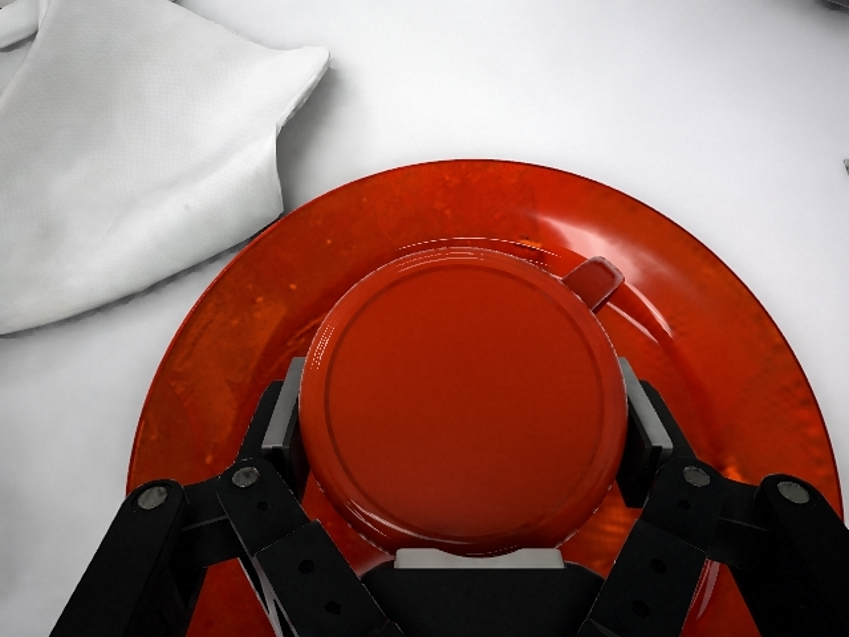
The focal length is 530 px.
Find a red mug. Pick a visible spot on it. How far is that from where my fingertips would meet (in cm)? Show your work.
Where the fingertips would meet: at (454, 359), depth: about 16.4 cm
Red mug: at (459, 376), depth: about 12.8 cm
Ahead = object depth - fingertip depth = 12.8 - 16.4 = -3.6 cm
Right of the fingertips: about -0.1 cm
Down from the fingertips: about 0.1 cm
Straight-line distance = sqrt(ahead^2 + right^2 + down^2) = sqrt((-3.6)^2 + (-0.1)^2 + 0.1^2) = 3.6 cm
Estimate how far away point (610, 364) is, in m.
0.128
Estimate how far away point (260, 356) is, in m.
0.217
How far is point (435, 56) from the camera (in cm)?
29.8
